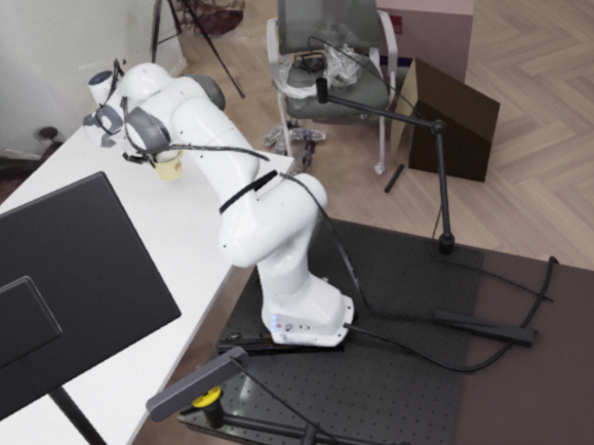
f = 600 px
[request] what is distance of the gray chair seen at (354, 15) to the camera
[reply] Its depth is about 9.3 ft.
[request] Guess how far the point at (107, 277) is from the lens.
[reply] I'd say 2.5 ft.
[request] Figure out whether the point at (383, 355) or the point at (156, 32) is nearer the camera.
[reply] The point at (383, 355) is closer.
